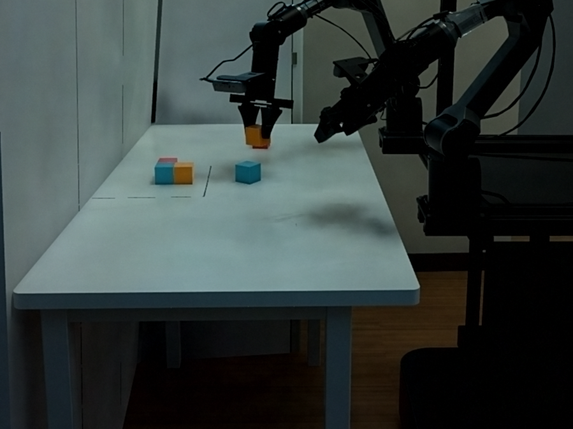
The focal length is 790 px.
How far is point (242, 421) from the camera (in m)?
2.127
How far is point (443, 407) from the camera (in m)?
1.854
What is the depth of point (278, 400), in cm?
223.0
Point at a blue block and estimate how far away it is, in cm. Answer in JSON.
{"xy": [246, 174], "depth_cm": 170.0}
